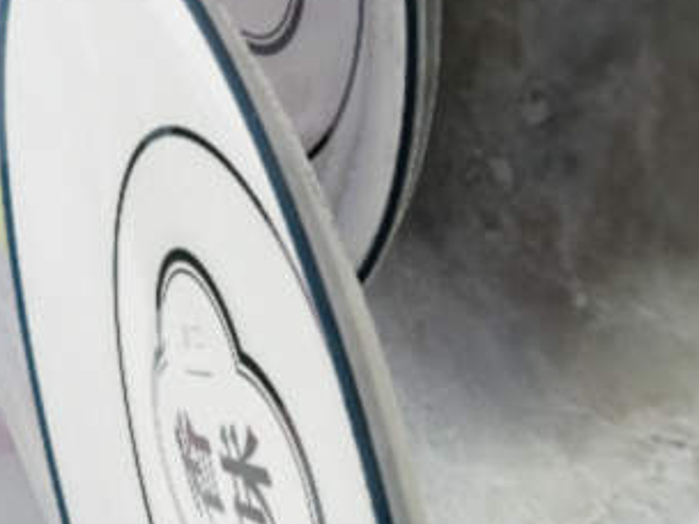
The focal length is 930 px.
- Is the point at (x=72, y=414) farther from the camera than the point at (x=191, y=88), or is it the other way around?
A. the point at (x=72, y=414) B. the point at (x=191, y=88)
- A.
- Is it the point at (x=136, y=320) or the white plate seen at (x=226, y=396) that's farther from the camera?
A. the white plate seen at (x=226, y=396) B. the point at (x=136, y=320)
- B.
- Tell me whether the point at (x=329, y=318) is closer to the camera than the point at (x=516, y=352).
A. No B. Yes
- B.
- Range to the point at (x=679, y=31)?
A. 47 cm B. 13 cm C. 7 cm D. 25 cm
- B.
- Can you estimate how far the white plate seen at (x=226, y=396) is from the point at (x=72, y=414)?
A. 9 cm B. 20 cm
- A.
